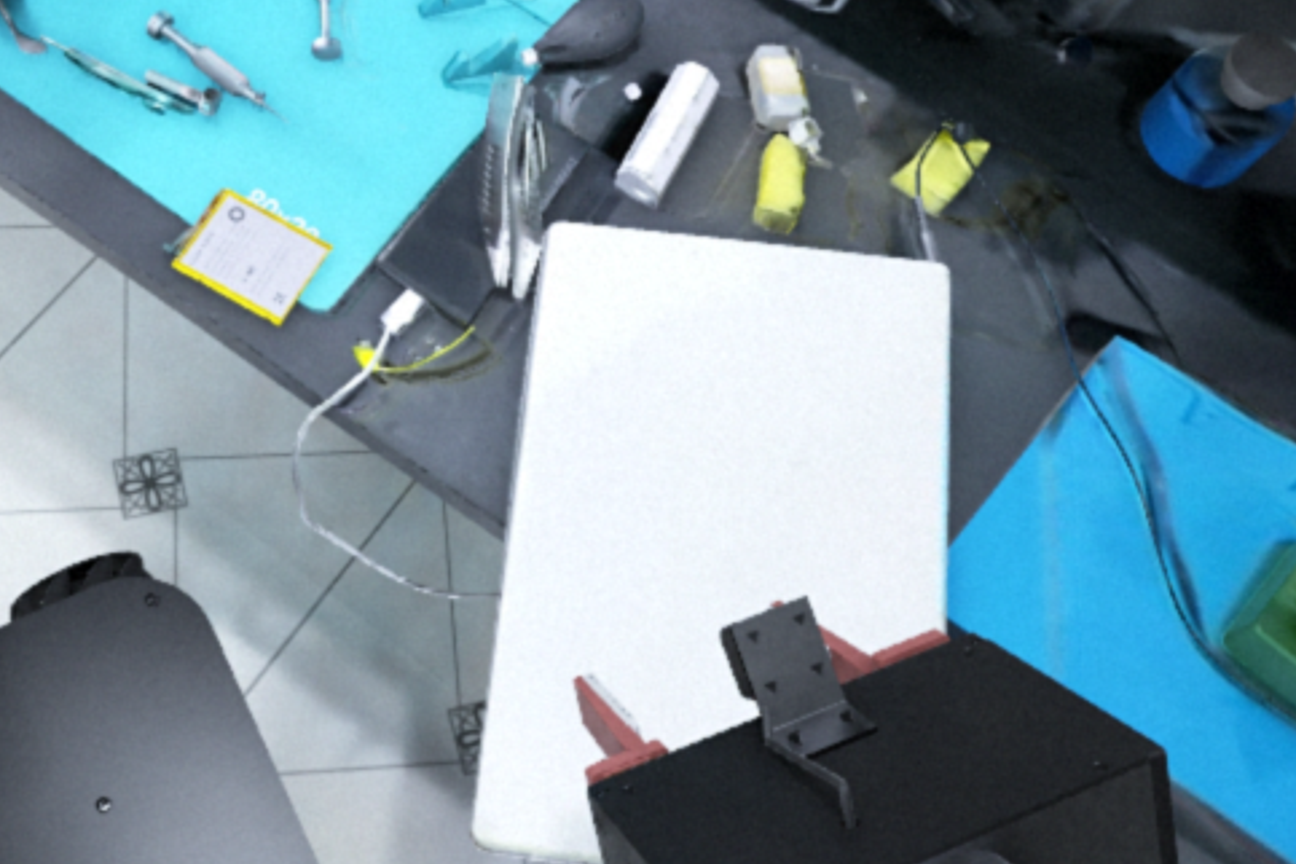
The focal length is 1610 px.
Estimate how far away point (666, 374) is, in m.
0.966
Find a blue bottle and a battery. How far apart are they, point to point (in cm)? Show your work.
Blue bottle: pixel (1230, 105), depth ≈ 105.4 cm
Battery: pixel (242, 264), depth ≈ 98.9 cm
Gap across the image ≈ 64.6 cm
Depth gap = 105.4 - 98.9 = 6.5 cm
Total distance = √(gap across the image² + depth gap²) = √(64.6² + 6.5²) = 64.9 cm
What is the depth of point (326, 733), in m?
1.724
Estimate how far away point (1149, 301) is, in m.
1.065
